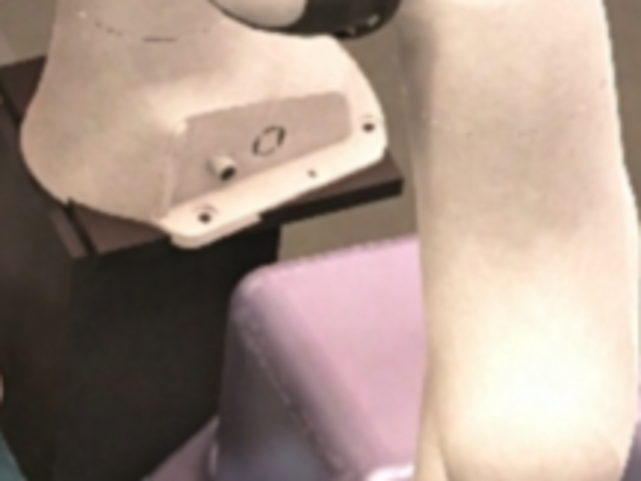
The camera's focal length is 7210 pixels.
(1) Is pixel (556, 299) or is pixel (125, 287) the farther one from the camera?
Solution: pixel (125, 287)
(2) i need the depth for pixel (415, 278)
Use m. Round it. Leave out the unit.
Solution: 4.3
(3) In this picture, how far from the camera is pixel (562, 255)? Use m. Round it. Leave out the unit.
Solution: 3.8
